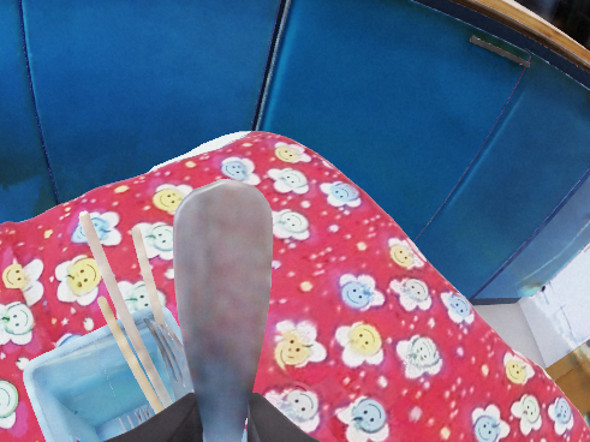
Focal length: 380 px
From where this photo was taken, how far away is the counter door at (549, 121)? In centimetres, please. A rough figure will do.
69 centimetres.
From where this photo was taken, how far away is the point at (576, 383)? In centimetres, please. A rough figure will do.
107 centimetres.
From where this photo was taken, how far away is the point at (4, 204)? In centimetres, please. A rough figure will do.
66 centimetres.
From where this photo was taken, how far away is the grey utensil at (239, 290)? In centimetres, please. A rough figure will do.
6 centimetres.
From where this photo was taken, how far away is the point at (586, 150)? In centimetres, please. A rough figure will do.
77 centimetres.
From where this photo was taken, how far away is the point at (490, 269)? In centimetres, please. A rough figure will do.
114 centimetres.
